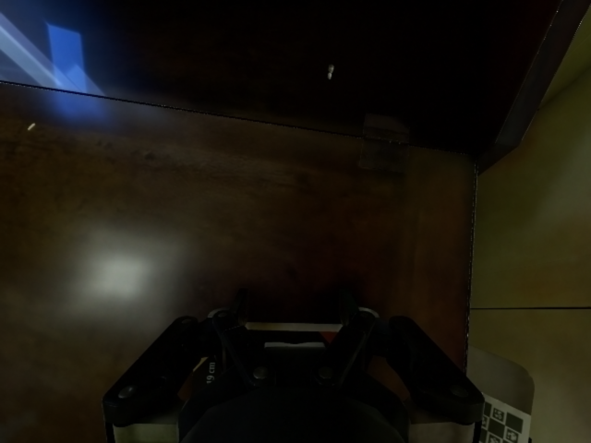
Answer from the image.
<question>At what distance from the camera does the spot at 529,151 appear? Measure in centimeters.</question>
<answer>The spot at 529,151 sits about 73.8cm away.</answer>
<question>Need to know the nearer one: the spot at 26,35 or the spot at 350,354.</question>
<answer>Looks like the spot at 350,354.</answer>
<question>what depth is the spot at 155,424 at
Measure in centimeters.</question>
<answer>I'd say 8.9cm.</answer>
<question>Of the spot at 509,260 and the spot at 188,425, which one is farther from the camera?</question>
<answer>I'd go with the spot at 509,260.</answer>
